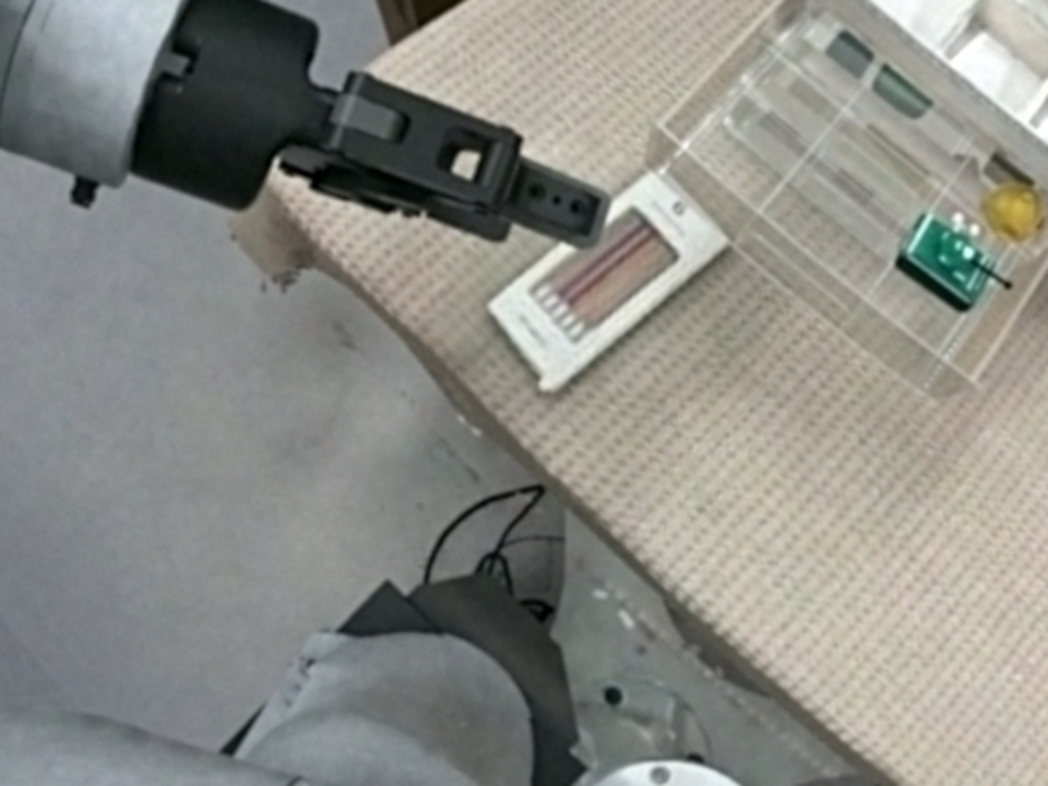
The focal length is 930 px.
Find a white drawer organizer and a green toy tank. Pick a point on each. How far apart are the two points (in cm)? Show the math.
White drawer organizer: at (902, 124), depth: about 51.9 cm
Green toy tank: at (949, 276), depth: about 47.6 cm
Gap in the image plane: about 9.2 cm
Depth gap = 51.9 - 47.6 = 4.3 cm
Total distance = sqrt(gap in the image plane^2 + depth gap^2) = sqrt(9.2^2 + 4.3^2) = 10.2 cm
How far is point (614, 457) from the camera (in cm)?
58.3
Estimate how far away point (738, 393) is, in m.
0.60
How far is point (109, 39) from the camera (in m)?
0.24
